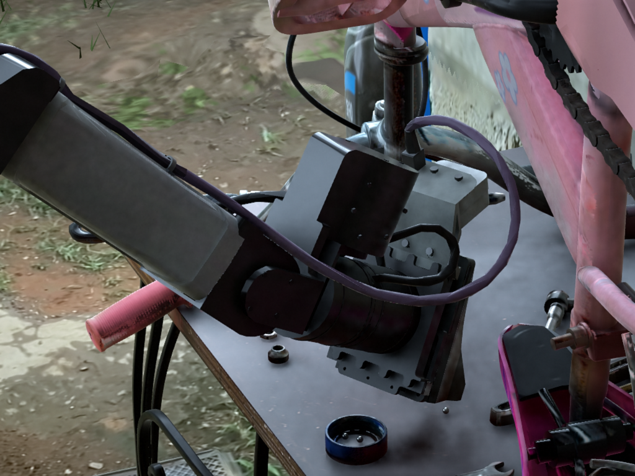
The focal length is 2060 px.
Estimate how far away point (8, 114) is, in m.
1.060
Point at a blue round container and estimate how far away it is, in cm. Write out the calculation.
Location: (349, 452)
Endpoints: (324, 440), (387, 440)
Size in the image = 387 − 324 = 63 px
True size ≈ 4.3 cm
Depth = focal length × true size / size in the image = 2060 × 4.3 / 63 = 140.6 cm
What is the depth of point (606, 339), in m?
1.221
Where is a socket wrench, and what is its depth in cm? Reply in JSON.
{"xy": [554, 312], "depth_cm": 155.3}
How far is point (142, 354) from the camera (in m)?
1.775
